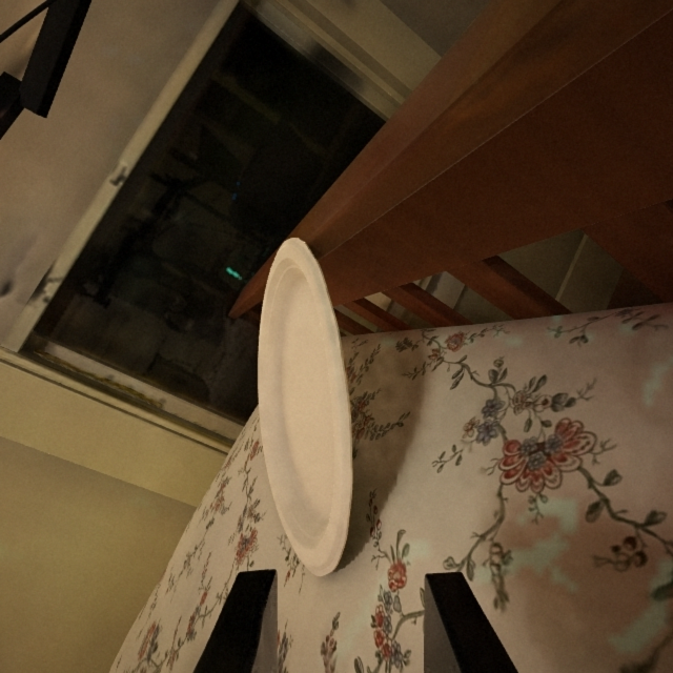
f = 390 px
> How far is it from the paper plate at (314, 417) over to pixel (621, 258)?
218mm
> Estimate the distance between the camera and the paper plate at (314, 417).
302mm
> Report the depth value at pixel (303, 55).
871mm
